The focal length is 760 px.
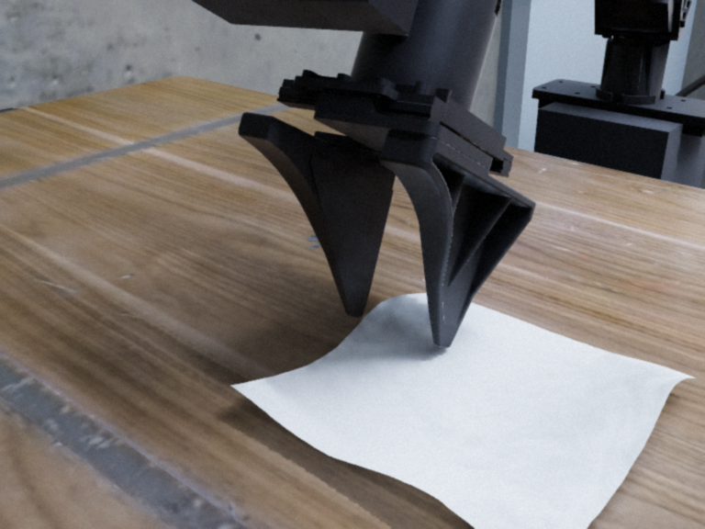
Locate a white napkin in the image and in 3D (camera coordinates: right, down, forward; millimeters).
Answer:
(497,409), at (63, 63, 332)

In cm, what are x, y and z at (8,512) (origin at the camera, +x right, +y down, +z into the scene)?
(-12.8, 9.3, 28.3)

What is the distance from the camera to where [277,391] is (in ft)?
1.089

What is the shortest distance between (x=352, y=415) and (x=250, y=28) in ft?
2.712

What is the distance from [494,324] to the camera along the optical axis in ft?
1.280

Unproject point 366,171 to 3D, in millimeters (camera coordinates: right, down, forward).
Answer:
(7, -47, 384)

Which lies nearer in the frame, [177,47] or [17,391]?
[17,391]

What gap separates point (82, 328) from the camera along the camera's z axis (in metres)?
0.404

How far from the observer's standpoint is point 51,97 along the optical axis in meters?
0.858

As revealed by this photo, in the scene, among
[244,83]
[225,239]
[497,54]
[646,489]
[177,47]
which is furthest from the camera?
[497,54]

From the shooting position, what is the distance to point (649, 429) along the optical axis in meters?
0.298

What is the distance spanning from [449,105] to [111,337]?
21.3 centimetres

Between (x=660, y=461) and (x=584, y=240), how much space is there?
21.9 centimetres

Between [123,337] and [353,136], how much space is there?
16.6cm

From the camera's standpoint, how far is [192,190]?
59.2cm

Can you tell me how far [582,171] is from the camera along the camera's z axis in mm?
625

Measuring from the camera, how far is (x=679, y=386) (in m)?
0.352

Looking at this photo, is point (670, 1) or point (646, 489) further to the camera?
point (670, 1)
